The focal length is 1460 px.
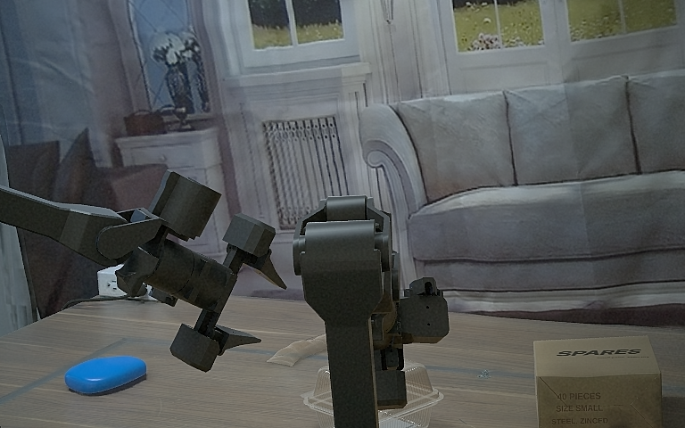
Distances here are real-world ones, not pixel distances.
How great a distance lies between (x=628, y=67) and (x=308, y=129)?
54.4 cm

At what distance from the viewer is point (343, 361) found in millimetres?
1305

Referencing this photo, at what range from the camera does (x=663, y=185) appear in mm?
2186

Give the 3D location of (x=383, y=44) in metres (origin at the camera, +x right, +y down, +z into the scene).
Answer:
(0.066, -0.270, 2.318)

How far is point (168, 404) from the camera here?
2.013 metres

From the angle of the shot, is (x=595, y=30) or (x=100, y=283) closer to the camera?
(x=595, y=30)

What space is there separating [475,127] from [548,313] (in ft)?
1.028

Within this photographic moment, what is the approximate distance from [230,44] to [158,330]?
1.606 feet

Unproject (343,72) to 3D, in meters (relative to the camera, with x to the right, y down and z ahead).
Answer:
(0.002, -0.228, 2.352)

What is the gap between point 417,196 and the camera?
2348mm

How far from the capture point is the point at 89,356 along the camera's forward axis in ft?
7.405

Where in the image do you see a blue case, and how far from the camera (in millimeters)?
[111,371], 2080 millimeters

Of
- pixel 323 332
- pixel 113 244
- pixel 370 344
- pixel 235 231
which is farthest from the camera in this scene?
pixel 323 332

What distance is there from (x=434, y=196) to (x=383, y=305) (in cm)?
85.6

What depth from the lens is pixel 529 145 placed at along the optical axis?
2.224m

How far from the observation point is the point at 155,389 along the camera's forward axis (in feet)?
6.828

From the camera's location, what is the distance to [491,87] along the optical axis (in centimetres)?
224.2

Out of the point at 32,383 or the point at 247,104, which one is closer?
the point at 32,383
